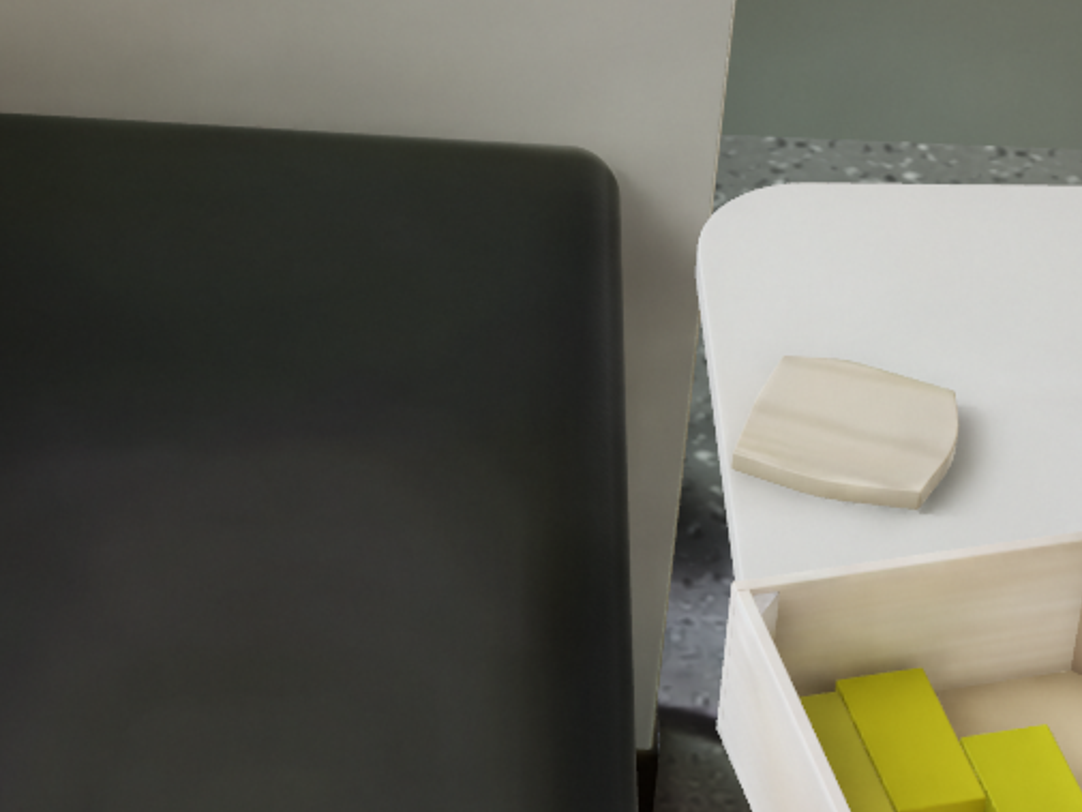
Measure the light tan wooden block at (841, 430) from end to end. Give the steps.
Actual size ≈ 7.1 cm
Edges: (752, 404), (950, 462)
Size in pixels = √((950 - 752)² + (462 - 404)²) = 206 px
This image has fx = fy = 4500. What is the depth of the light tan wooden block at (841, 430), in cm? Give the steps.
Depth = focal length × actual size / size in pixels = 4500 × 7.1 / 206 = 155.1 cm
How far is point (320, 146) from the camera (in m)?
2.086
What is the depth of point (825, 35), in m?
3.026
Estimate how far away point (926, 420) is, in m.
1.540
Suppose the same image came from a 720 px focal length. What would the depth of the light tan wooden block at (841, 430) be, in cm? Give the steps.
Depth = focal length × actual size / size in pixels = 720 × 7.1 / 206 = 24.8 cm
